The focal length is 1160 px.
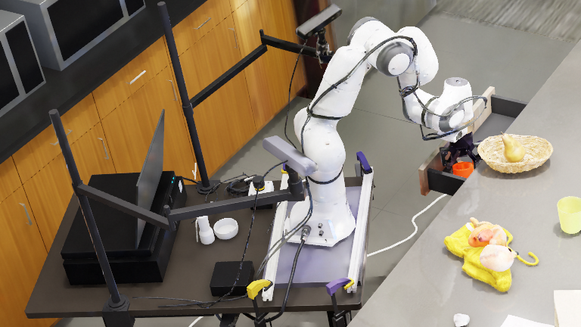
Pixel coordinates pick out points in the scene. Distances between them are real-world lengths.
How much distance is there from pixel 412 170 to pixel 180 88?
1.78 m

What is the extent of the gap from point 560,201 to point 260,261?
0.92 m

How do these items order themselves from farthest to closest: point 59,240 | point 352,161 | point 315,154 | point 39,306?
point 352,161 > point 59,240 > point 39,306 > point 315,154

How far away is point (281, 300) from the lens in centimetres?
338.6

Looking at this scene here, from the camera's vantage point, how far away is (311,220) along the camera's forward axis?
3.48 metres

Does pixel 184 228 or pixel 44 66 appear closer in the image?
pixel 184 228

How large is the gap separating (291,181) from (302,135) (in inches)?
15.03

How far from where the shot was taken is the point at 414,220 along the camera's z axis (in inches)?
191.11

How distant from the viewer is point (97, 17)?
454.7 cm

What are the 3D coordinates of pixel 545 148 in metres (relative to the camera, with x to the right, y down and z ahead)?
(0.785, -0.045, 3.554)

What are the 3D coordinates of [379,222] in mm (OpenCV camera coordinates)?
(375, 250, 4877)

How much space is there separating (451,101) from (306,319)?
132.4cm

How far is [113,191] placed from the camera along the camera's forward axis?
3.73 metres

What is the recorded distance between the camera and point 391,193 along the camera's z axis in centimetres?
502.2

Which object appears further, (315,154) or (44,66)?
(44,66)

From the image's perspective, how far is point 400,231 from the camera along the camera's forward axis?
481.3 centimetres

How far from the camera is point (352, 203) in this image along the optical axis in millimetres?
3658
